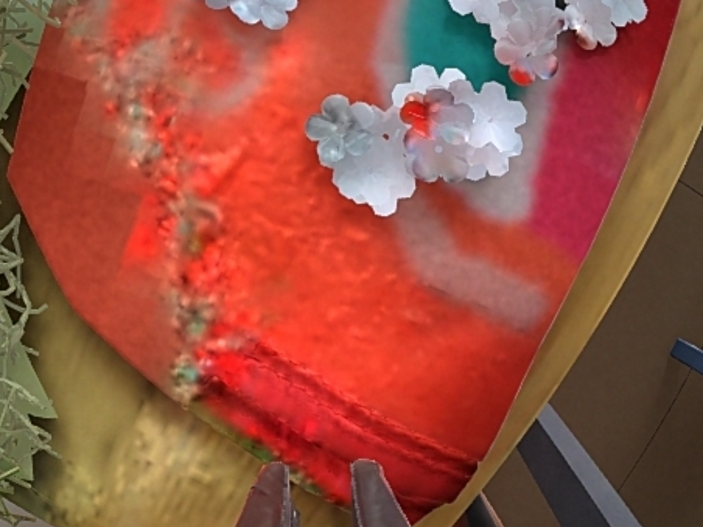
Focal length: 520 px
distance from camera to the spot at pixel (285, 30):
15.7 cm
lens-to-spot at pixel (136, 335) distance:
17.0 cm
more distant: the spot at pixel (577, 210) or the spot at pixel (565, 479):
the spot at pixel (565, 479)
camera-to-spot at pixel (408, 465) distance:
18.7 cm
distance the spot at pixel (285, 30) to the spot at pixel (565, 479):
45.9 cm
